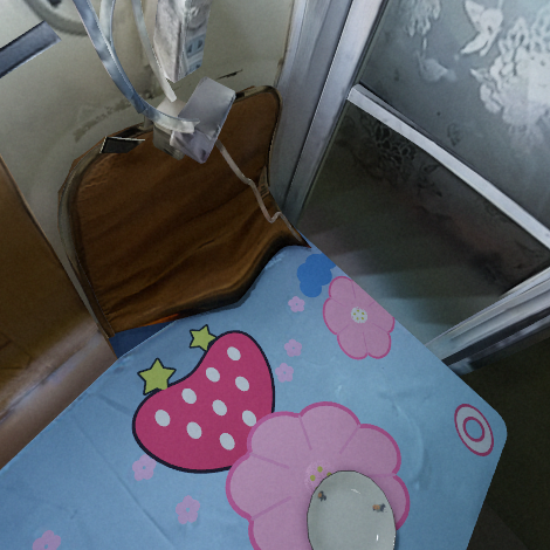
Is the cord near column 254, row 190 or is the spot at column 133, row 306 the farther one from the camera?
A: the spot at column 133, row 306 B: the cord near column 254, row 190
A
Need depth of the large white flowered plate near column 366, row 549 from the camera.
A: 128.3 cm B: 49.9 cm C: 80.0 cm
B
From the camera, how far is the spot at column 187, row 159?
A: 26.9 cm B: 168.0 cm C: 91.3 cm D: 49.6 cm
D
How far does the spot at column 117, row 310 lie from the point of view of this shot?
A: 39.9 cm B: 56.3 cm
B
If I'm looking through this camera, how far away is the spot at column 201, row 236?
A: 188.4 cm B: 130.7 cm C: 62.9 cm D: 90.7 cm
C
